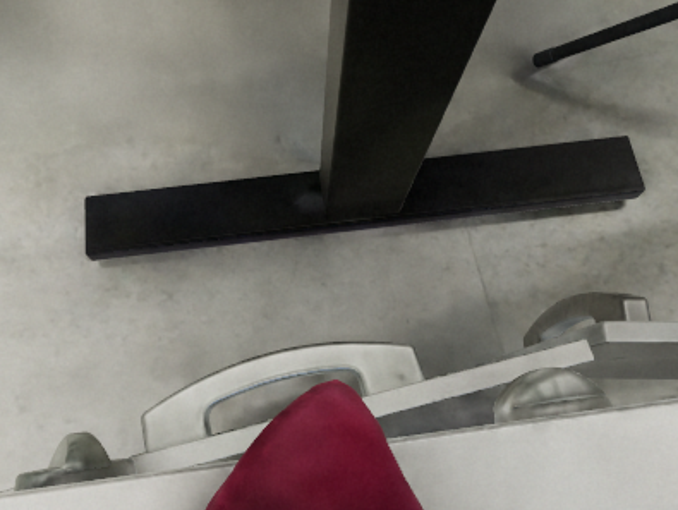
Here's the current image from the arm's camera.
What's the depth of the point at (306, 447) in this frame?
It's roughly 90 millimetres from the lens.

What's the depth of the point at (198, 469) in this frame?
It's roughly 122 millimetres from the lens.

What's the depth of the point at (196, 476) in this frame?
It's roughly 121 millimetres from the lens.

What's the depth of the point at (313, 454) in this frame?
It's roughly 89 millimetres from the lens.

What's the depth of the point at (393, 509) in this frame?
It's roughly 87 millimetres from the lens.

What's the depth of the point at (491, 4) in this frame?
It's roughly 300 millimetres from the lens.

